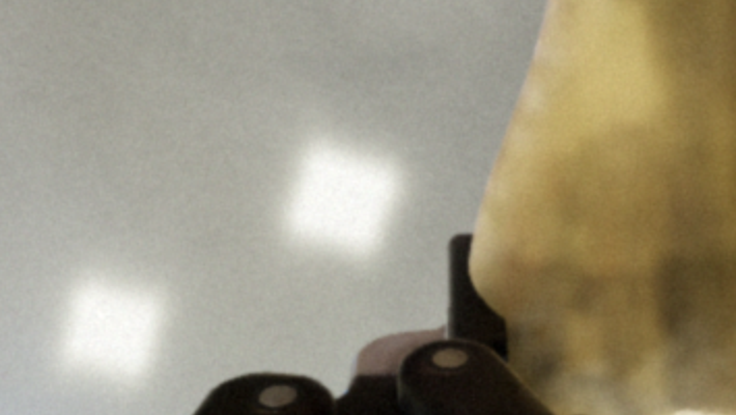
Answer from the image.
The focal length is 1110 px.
Compute the depth of the spot at pixel x=535, y=229 in camera coordinates. In m, please.
~0.128 m

Based on this photo, what's the distance between the spot at pixel x=535, y=229 and the spot at pixel x=658, y=289 in m?
~0.017 m

Range to the spot at pixel x=627, y=19 in m?
~0.113 m

what is distance of the spot at pixel x=730, y=347 to the camera
In m, please.
~0.117 m

